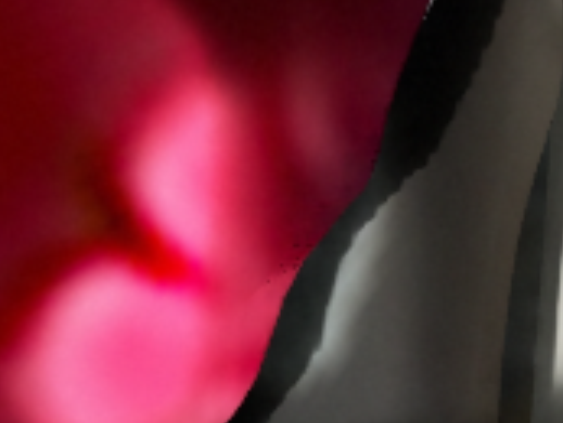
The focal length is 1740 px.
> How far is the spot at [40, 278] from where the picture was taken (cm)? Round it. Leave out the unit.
8
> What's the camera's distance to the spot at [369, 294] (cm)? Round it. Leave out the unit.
9
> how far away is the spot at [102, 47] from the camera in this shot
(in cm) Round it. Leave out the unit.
8
